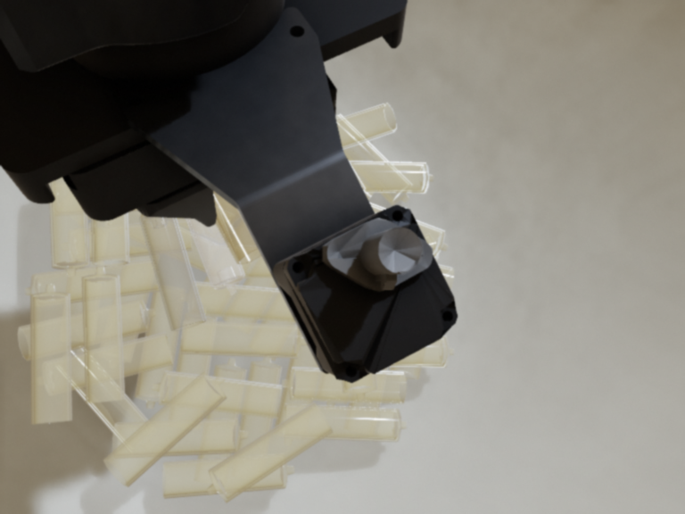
Measured from the camera, the translucent vial located at column 418, row 182 is 31.0 cm away.
Measured from the camera, point column 657, row 280 is 27.7 cm away.
Measured from the camera, point column 529, row 377 is 29.5 cm away.
Measured from the camera, point column 447, row 141 is 32.5 cm away.
